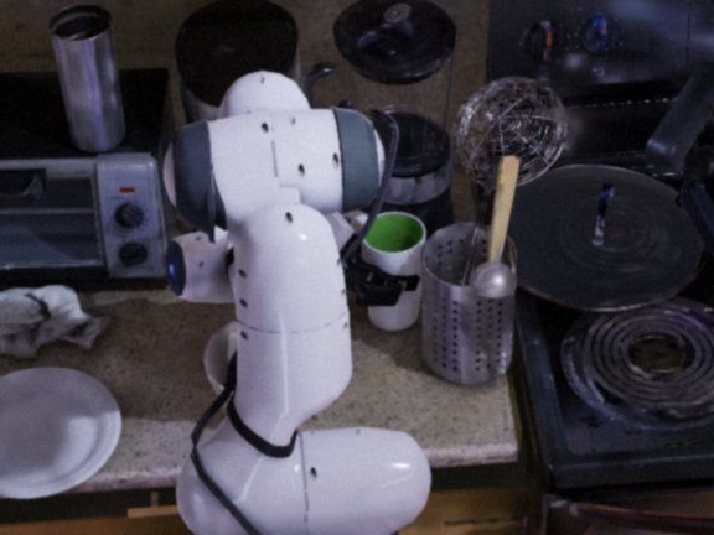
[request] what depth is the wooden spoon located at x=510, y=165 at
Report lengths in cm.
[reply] 232 cm
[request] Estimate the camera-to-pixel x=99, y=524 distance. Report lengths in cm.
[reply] 243 cm
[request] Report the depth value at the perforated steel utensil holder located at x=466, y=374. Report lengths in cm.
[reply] 240 cm
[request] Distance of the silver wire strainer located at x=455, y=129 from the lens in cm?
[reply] 240 cm
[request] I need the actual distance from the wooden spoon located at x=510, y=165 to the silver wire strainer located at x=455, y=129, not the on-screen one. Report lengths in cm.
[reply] 12 cm
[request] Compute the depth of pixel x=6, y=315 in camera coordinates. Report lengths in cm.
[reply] 249 cm
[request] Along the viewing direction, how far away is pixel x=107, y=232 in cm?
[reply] 249 cm
